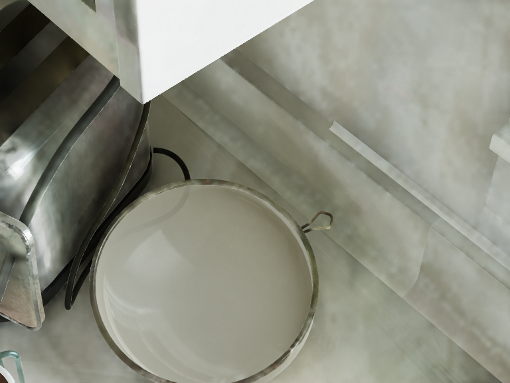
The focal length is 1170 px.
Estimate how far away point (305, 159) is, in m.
1.129
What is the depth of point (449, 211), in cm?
102.9
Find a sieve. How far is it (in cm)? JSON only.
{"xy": [218, 320], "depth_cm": 105.8}
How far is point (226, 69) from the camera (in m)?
1.153
